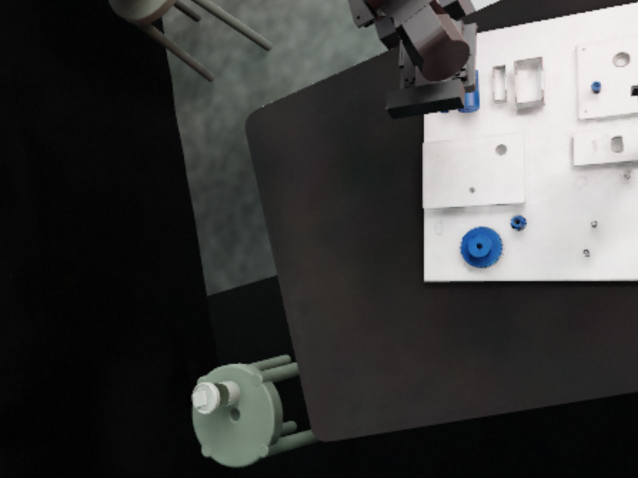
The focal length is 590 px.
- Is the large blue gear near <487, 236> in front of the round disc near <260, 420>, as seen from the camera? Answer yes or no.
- Yes.
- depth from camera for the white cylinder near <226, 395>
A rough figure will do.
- Somewhere near 133 cm.
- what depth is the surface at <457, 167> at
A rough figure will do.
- About 90 cm from the camera.
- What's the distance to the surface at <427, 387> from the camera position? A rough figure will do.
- 91 cm or so.
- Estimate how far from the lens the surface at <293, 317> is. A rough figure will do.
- The surface at <293, 317> sits about 103 cm away.
